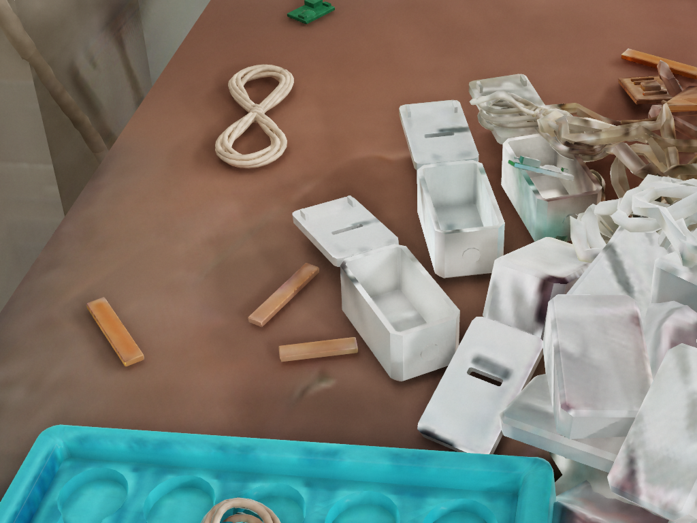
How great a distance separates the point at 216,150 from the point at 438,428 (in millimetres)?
112

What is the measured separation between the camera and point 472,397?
8.78 inches

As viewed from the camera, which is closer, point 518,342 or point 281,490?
point 281,490

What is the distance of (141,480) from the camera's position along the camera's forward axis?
0.680 feet

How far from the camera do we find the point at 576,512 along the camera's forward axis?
190 millimetres

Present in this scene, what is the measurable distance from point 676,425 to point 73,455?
0.341ft

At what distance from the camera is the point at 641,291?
8.46 inches

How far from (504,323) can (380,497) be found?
1.92 inches

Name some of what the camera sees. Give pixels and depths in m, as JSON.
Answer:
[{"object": "open white case", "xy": [455, 221], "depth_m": 0.274}, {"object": "bundled wire", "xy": [484, 105], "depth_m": 0.283}, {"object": "orange strip", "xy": [317, 349], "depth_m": 0.241}, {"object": "cream cord hank", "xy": [282, 75], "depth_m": 0.329}]

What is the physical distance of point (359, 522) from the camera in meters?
0.198

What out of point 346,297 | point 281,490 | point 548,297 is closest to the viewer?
point 281,490

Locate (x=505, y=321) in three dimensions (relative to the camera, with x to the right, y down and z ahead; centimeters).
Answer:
(3.0, 1.1, 23.1)

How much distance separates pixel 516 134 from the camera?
0.924ft

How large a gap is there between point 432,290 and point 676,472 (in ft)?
0.237

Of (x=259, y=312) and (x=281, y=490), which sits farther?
(x=259, y=312)

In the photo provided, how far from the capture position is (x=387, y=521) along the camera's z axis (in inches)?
7.75

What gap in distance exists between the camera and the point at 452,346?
0.768ft

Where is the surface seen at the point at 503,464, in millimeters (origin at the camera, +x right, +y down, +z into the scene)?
(25, 33, 195)
